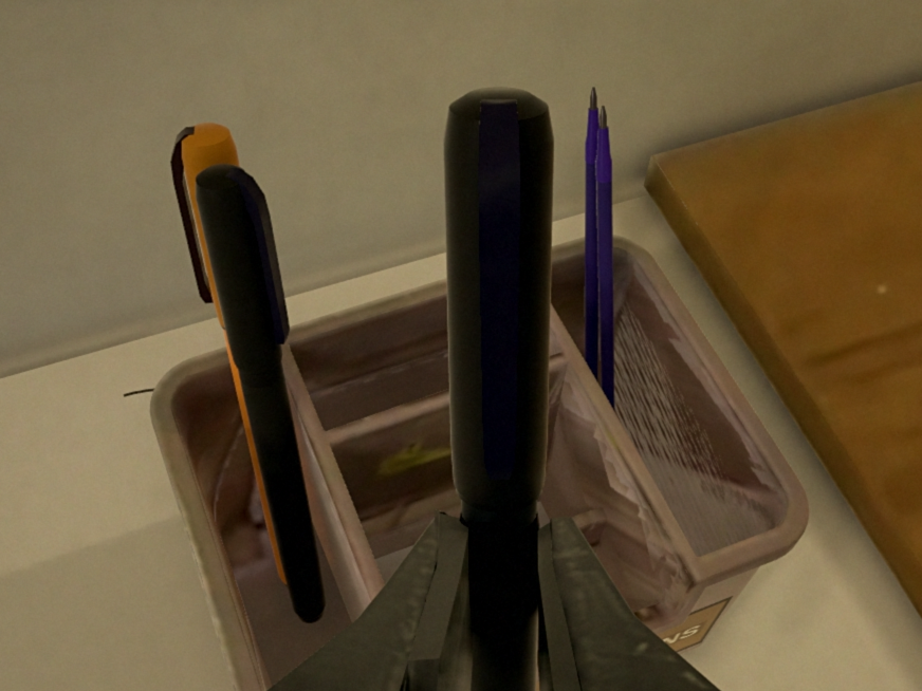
the black pen located at column 277, row 429 sideways correction ... 0.053 meters to the left
the ink refill located at column 608, row 302 side relative to gripper (left/right) ... right
the black cylinder located at column 508, row 199 from gripper fingertips ... 0.047 meters
